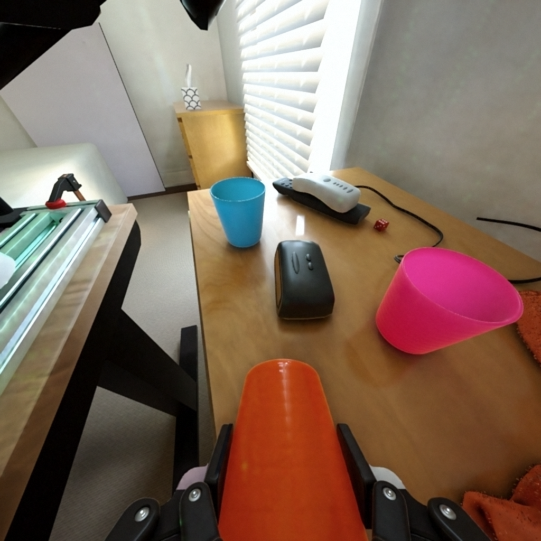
The black rounded case @ x=313, y=286 is approximately 67 mm in width.
Along the camera's viewing axis, the black rounded case @ x=313, y=286 is 198 mm out.
The span of the white remote control @ x=313, y=185 along its longest direction is 122 mm.
Tip to tip, the blue cup @ x=233, y=203 measures about 103 mm.
The blue cup @ x=233, y=203 measures 65 mm across.
